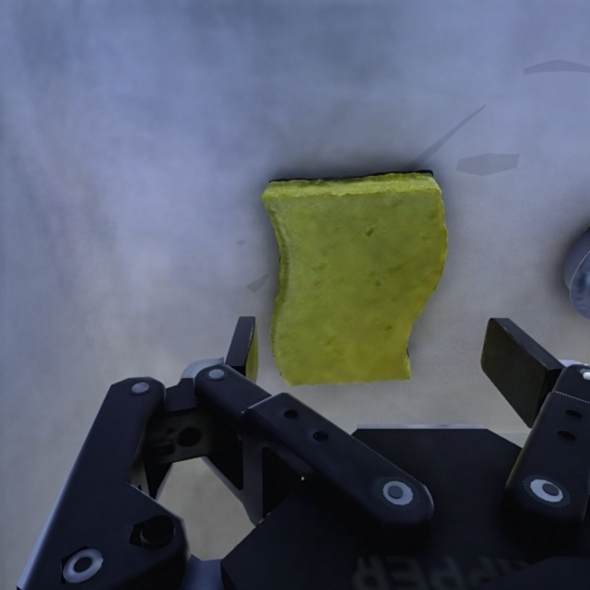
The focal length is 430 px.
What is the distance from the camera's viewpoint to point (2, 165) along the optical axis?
142 mm

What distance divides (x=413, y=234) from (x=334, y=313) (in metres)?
0.054

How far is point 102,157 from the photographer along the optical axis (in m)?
0.172

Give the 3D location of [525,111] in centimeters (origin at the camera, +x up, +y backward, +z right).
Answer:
(7.1, -16.7, 8.9)

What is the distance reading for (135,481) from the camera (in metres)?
0.085

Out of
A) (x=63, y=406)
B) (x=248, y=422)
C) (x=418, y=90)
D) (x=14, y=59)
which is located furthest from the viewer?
(x=63, y=406)

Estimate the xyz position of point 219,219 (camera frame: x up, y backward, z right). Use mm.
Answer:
(34, -193, -34)

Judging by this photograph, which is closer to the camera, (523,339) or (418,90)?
(523,339)

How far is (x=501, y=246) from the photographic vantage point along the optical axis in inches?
8.19

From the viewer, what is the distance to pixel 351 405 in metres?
0.287

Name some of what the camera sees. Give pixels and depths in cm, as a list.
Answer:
- yellow green sponge (393, 227): 17.4 cm

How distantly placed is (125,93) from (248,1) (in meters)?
0.055

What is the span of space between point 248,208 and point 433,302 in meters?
0.111

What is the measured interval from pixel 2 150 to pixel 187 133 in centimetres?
6.3

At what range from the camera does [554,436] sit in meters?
0.086

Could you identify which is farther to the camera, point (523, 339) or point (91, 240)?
point (91, 240)

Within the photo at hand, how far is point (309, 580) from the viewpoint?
65mm

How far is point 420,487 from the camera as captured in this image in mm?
73
